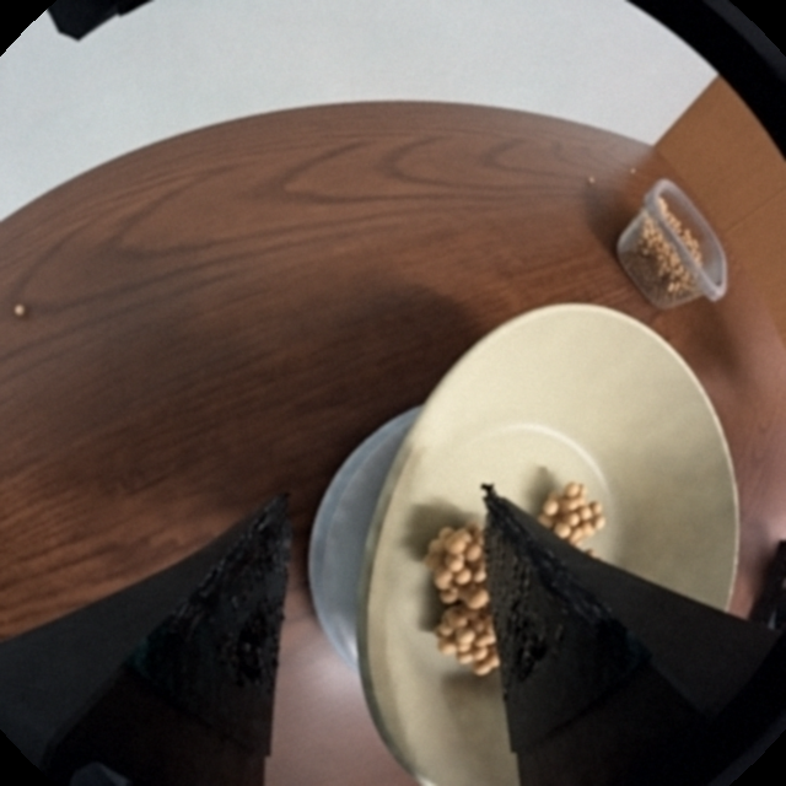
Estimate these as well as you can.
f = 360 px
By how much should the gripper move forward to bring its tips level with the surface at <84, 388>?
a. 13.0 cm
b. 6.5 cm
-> b
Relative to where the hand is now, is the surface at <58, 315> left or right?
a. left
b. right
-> a
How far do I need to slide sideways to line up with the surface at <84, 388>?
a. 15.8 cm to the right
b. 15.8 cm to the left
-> b
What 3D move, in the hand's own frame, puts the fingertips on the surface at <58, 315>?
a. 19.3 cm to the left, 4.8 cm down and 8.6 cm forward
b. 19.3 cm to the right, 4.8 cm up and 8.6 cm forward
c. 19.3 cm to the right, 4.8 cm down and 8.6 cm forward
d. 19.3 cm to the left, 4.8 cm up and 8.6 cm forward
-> d
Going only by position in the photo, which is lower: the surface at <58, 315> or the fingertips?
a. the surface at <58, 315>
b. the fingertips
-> b
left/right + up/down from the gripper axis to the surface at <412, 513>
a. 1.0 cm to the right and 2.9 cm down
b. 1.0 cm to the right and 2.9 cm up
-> a
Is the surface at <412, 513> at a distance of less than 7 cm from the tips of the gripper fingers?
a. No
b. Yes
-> b
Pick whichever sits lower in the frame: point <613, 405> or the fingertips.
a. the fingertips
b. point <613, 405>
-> a
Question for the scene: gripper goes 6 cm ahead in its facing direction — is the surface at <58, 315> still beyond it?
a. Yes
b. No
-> a
